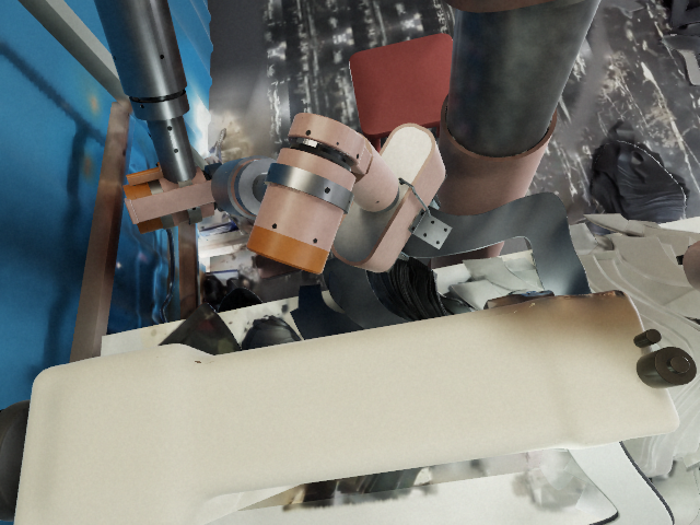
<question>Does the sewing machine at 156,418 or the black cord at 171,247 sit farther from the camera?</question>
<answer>the black cord</answer>
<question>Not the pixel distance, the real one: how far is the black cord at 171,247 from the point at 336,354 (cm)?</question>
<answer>97.2cm</answer>
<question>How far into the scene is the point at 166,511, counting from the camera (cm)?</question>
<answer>24.5cm</answer>
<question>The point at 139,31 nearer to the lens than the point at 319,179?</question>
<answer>no</answer>
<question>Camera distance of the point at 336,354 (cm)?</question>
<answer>25.9cm</answer>
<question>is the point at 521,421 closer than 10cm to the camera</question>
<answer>no</answer>
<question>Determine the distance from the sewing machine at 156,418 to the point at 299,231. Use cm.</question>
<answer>13.8cm</answer>
